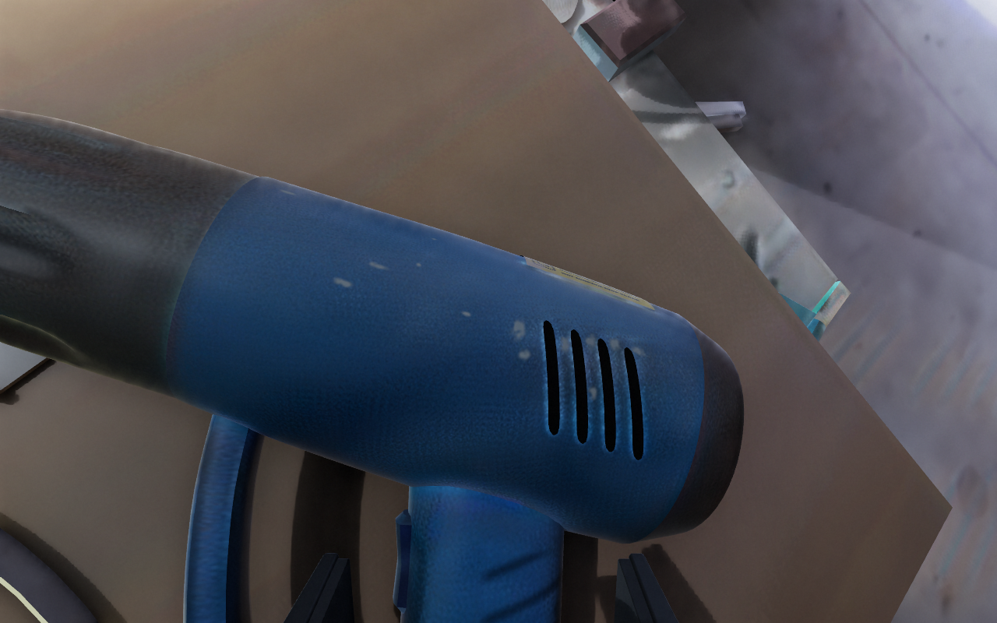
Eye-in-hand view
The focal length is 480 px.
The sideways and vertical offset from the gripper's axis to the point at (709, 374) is 6.3 centimeters right and 5.8 centimeters up.
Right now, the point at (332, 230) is 10.5 centimeters from the gripper tips.
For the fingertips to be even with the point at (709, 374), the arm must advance 1.5 centimeters.
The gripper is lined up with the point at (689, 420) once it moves 5.4 centimeters right and 4.8 centimeters up.
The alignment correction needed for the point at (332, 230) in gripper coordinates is 3.7 centimeters left and 9.8 centimeters up.
